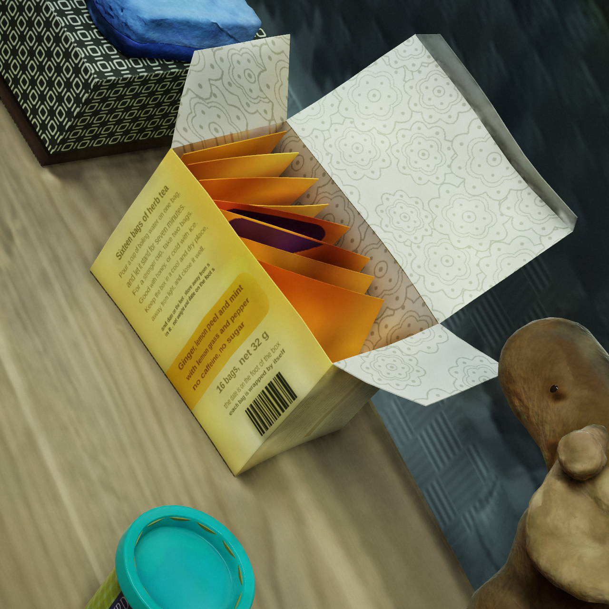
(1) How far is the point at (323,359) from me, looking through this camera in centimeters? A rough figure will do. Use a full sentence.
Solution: The photo places the point at (323,359) at a depth of 71 centimeters.
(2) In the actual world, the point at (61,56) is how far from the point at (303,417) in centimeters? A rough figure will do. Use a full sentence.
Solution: Between the point at (61,56) and the point at (303,417), the distance is 18 centimeters.
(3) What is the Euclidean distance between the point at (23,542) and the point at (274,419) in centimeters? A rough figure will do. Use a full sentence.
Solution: From the point at (23,542) to the point at (274,419) it is 11 centimeters.
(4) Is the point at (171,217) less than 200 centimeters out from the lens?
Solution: Yes
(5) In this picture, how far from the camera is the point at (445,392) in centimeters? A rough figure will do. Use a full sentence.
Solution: In this image, the depth of the point at (445,392) is roughly 71 centimeters.
